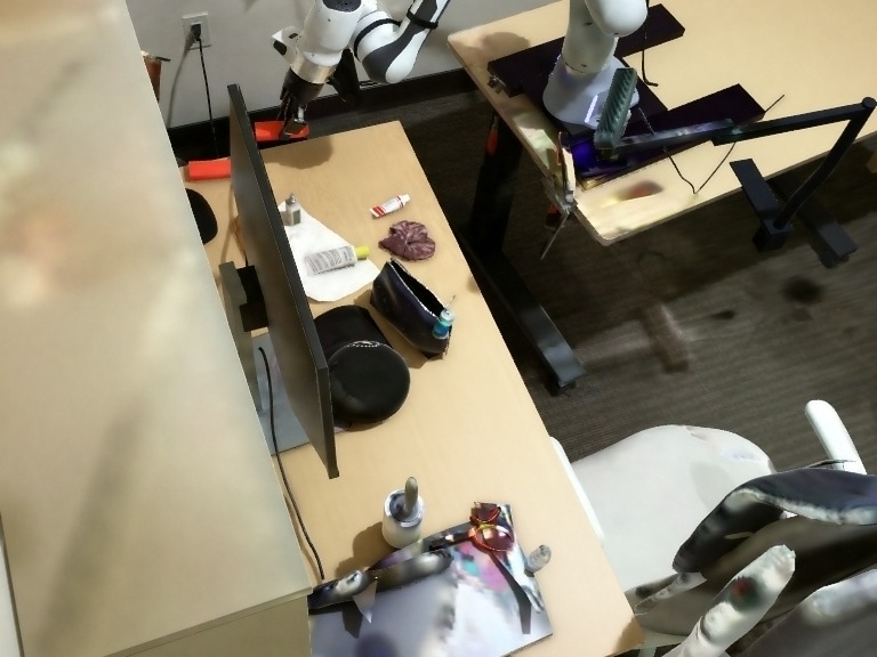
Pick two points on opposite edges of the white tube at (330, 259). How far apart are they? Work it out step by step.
Real size ≈ 10.1 cm
Edge pixels: (307, 265), (356, 254)
Apparent size = √((356 - 307)² + (265 - 254)²) = 50 px
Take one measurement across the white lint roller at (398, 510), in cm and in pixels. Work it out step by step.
Real size ≈ 6.5 cm
Edge pixels: (383, 509), (423, 514)
Apparent size = √((423 - 383)² + (514 - 509)²) = 40 px
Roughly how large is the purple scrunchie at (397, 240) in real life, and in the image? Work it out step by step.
Real size ≈ 9.8 cm
Edge pixels: (390, 232), (434, 249)
Apparent size = √((434 - 390)² + (249 - 232)²) = 47 px
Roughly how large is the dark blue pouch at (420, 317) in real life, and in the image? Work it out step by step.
Real size ≈ 19.3 cm
Edge pixels: (376, 276), (449, 343)
Apparent size = √((449 - 376)² + (343 - 276)²) = 99 px
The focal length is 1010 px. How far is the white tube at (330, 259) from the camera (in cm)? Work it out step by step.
Depth = focal length · real size / apparent size = 1010 · 10.1 / 50 = 204.0 cm
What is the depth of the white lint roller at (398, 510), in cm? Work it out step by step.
Depth = focal length · real size / apparent size = 1010 · 6.5 / 40 = 164.1 cm
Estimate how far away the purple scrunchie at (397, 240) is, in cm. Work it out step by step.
Depth = focal length · real size / apparent size = 1010 · 9.8 / 47 = 210.6 cm
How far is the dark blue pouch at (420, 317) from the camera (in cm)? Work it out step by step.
Depth = focal length · real size / apparent size = 1010 · 19.3 / 99 = 196.9 cm
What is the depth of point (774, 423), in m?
2.81
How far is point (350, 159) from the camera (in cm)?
218.4
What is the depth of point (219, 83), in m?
3.00
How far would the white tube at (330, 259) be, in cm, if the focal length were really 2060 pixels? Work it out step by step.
Depth = focal length · real size / apparent size = 2060 · 10.1 / 50 = 416.1 cm
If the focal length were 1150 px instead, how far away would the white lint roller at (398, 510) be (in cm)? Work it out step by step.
Depth = focal length · real size / apparent size = 1150 · 6.5 / 40 = 186.9 cm
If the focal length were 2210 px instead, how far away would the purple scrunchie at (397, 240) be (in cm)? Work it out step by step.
Depth = focal length · real size / apparent size = 2210 · 9.8 / 47 = 460.8 cm
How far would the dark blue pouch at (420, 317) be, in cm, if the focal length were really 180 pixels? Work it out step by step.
Depth = focal length · real size / apparent size = 180 · 19.3 / 99 = 35.1 cm
